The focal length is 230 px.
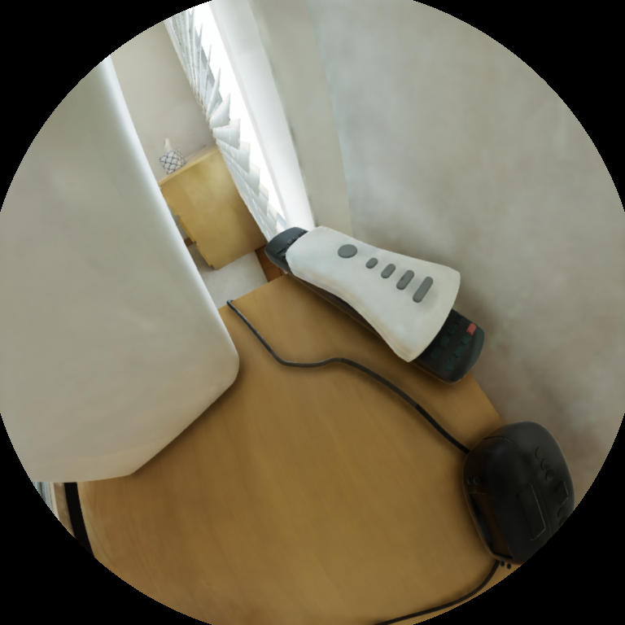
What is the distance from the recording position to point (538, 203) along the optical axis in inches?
2.44

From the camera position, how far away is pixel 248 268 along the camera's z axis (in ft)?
4.72

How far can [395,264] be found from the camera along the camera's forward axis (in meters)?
0.14

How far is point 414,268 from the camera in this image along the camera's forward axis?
13.3 centimetres

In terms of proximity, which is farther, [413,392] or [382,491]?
[413,392]

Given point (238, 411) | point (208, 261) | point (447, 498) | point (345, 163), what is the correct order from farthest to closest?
point (208, 261), point (345, 163), point (238, 411), point (447, 498)

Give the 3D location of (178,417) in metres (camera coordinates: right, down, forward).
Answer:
(-0.094, 0.074, 0.128)

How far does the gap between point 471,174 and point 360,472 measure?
0.19 metres

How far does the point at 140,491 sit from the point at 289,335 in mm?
214

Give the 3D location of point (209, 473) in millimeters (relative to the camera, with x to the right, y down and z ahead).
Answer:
(-78, 122, 128)

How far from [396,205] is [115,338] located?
8.59 inches

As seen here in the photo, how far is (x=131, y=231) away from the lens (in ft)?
0.18

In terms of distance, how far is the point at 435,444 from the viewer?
113 mm

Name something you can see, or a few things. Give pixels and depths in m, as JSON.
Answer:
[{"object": "black rounded gadget", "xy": [508, 476], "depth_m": 0.061}]

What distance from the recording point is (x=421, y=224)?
0.16m

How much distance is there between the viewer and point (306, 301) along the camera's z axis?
20.1 cm

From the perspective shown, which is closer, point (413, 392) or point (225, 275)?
point (413, 392)

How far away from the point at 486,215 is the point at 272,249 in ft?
0.62
